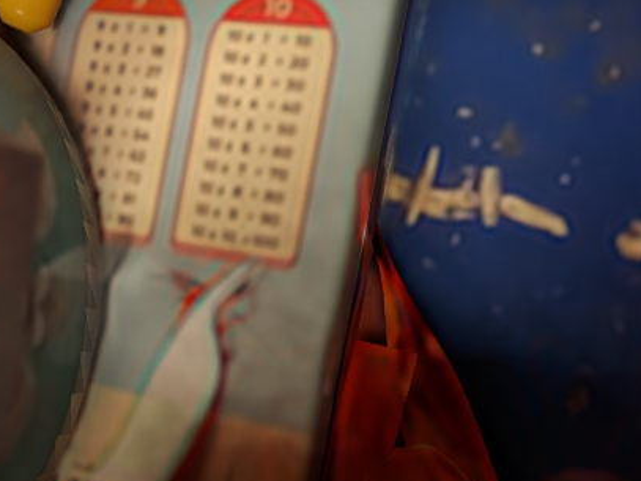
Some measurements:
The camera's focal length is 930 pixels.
**distance from camera to point (136, 382)?**
19cm

**What distance is point (151, 399) from the camera at?**
19cm

**Give an estimate of the distance between point (588, 372) and point (279, 71).**
9cm

**I'd like the distance from the camera to point (279, 71).**
19cm

**Estimate the real-world distance between point (151, 399) and point (413, 0).**
10cm

